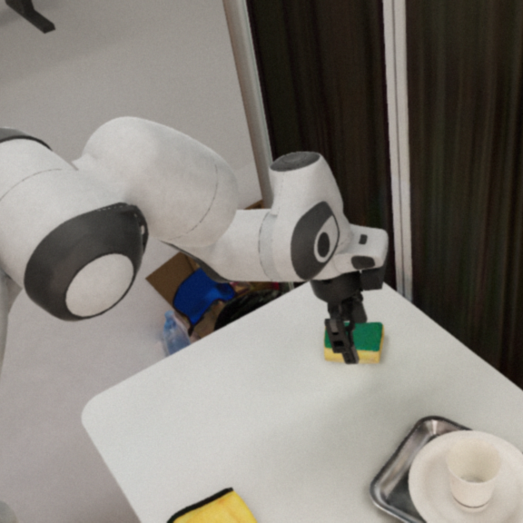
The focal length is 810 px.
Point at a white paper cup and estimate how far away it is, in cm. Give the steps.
Pixel: (460, 467)
Edges: (470, 436), (482, 510)
Apparent span = sqrt((482 - 470)^2 + (510 - 436)^2) = 75 px
Real span: about 10.5 cm
Distance from the camera = focal length * real span / apparent span = 810 * 10.5 / 75 = 113.4 cm
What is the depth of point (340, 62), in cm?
152.5
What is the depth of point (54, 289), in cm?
67.1
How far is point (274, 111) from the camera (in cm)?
205.1
